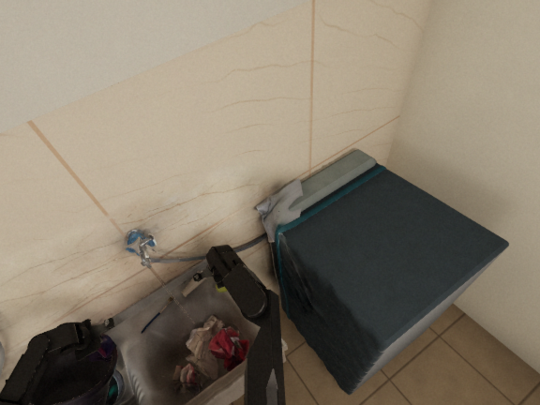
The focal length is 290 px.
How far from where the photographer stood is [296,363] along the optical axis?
1.834 metres

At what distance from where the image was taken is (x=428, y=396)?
1.709 meters

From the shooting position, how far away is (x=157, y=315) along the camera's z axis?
3.897 feet

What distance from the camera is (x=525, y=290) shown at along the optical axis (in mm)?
1560

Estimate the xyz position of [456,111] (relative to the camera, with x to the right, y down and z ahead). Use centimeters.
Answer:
(78.7, -39.5, 136.5)

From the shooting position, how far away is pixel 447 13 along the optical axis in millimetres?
1196

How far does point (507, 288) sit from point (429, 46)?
125.7 centimetres

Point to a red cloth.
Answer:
(227, 351)

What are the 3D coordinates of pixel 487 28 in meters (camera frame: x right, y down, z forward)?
(0.751, -0.614, 1.129)

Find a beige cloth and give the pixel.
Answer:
[213,324]

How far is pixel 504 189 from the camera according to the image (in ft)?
4.534

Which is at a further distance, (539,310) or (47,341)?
(539,310)

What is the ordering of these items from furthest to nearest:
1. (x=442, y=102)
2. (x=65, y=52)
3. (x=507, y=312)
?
1. (x=507, y=312)
2. (x=442, y=102)
3. (x=65, y=52)

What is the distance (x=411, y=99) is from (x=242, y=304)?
129.2 cm

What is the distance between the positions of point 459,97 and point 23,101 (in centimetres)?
153.7

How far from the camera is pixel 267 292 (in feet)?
2.682

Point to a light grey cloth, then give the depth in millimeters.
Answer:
(269,228), 1295 millimeters

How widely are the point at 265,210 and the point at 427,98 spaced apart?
909 mm

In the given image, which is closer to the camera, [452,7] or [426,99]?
[452,7]

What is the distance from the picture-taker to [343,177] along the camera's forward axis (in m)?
1.364
